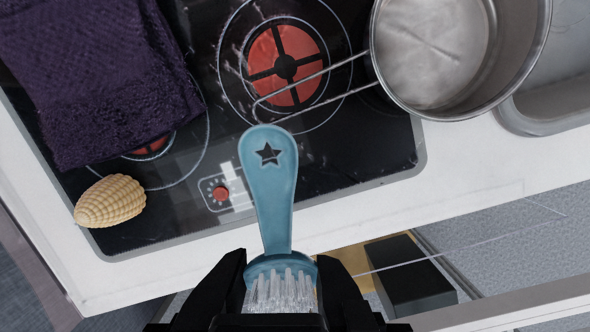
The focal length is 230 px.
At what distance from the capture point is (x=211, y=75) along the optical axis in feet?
0.512

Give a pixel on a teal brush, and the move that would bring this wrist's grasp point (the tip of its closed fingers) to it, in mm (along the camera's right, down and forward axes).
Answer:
(297,272), offset (8, -3, -11)

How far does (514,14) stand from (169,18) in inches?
8.40

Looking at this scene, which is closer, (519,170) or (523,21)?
(523,21)

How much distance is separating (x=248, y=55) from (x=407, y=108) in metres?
0.107

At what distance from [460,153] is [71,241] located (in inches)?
12.85

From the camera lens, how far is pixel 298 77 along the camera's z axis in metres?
0.157

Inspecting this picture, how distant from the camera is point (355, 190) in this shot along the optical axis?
17.8cm

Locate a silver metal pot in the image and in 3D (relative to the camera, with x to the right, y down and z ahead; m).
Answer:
[471,49], at (0.118, -0.078, 0.153)

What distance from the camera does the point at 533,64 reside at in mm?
128

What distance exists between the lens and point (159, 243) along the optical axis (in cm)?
18.9

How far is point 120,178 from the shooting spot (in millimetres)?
167

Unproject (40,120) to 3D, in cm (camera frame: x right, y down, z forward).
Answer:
(-15.4, -2.8, 13.8)

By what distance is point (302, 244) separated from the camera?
7.68 inches

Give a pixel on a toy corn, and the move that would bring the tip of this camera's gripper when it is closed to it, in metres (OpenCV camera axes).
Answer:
(92, 208), offset (-0.121, -0.030, 0.018)

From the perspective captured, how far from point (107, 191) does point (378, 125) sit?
0.633ft

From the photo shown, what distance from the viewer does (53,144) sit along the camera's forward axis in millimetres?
143

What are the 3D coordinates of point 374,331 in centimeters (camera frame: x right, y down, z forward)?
(2.6, 5.4, 7.4)

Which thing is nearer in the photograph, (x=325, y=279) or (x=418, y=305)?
(x=325, y=279)
